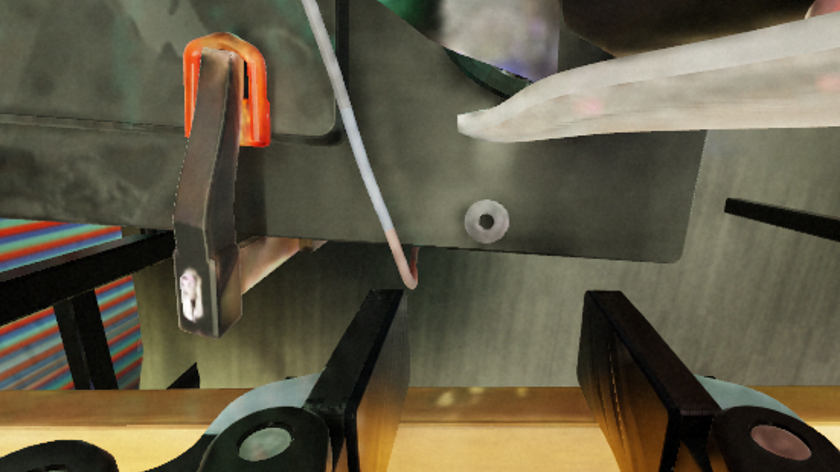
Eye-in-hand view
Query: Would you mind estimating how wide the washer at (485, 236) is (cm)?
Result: 1.9
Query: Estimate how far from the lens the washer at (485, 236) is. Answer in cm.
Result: 19.1
